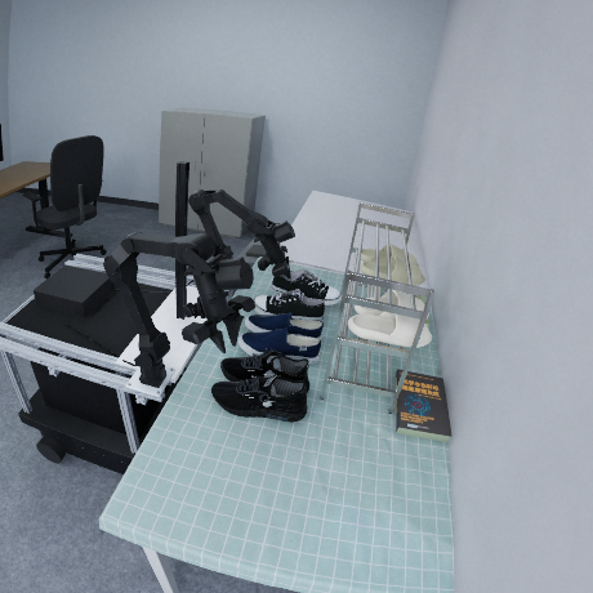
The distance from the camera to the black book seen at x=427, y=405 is 112 centimetres.
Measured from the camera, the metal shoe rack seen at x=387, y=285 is 93 centimetres away.
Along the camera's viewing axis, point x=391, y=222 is 265 centimetres out.
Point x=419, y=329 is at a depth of 96 centimetres.
